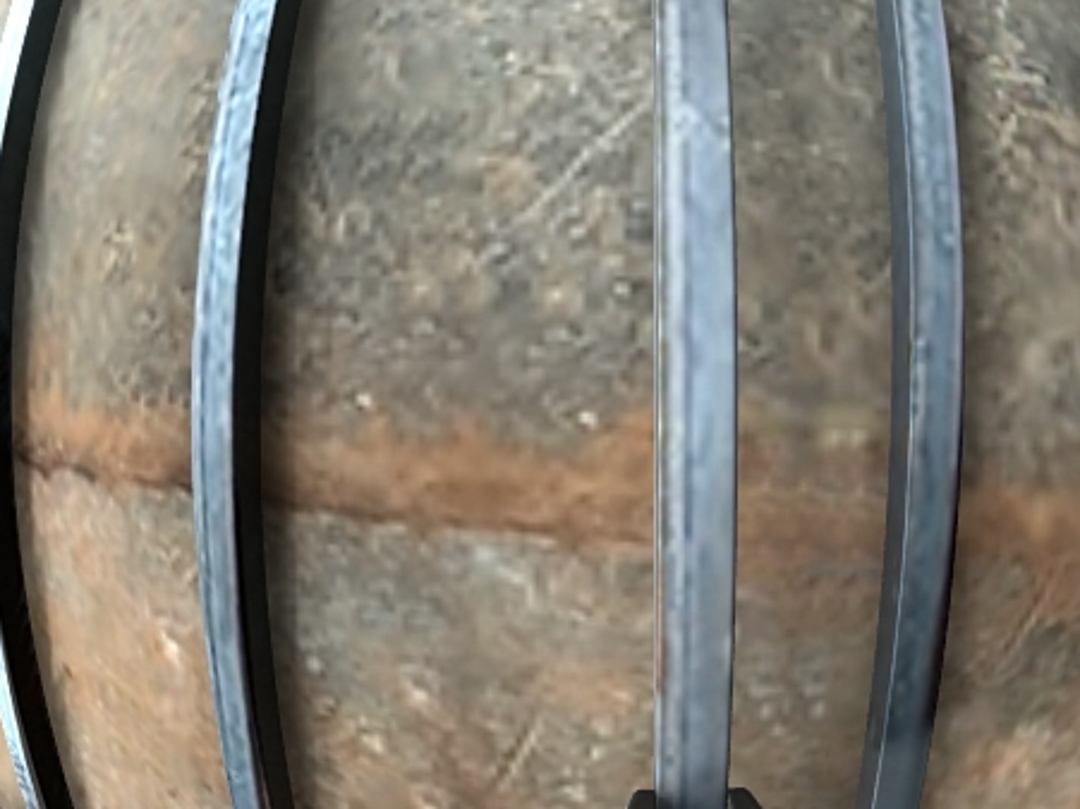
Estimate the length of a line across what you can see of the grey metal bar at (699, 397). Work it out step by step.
Physical size ≈ 1.1 cm
Edge pixels: (654, 397), (736, 397)
Size in pixels = 736 - 654 = 82 px
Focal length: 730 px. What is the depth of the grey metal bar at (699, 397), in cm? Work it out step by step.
Depth = focal length × physical size / size in pixels = 730 × 1.1 / 82 = 9.8 cm
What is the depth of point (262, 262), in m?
0.131
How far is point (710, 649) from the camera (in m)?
0.096
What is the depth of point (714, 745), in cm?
9.6
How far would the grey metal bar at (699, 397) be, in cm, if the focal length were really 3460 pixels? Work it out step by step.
Depth = focal length × physical size / size in pixels = 3460 × 1.1 / 82 = 46.4 cm
